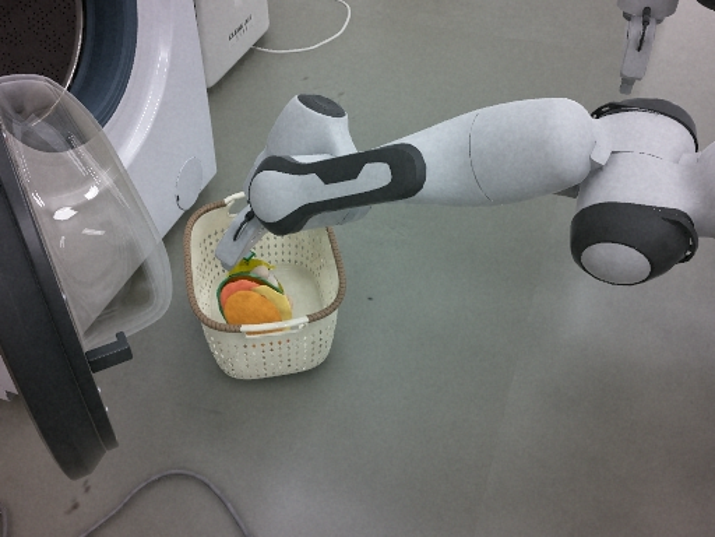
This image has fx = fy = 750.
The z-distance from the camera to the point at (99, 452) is 0.64 m.
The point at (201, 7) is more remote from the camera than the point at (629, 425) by 0.54 m.
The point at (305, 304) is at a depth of 1.28 m.
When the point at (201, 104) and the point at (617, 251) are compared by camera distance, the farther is the point at (201, 104).
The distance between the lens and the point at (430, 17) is 2.11 m.
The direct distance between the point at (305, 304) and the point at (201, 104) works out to 0.42 m.
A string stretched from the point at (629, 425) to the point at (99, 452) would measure 0.77 m.
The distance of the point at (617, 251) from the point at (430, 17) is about 1.54 m.
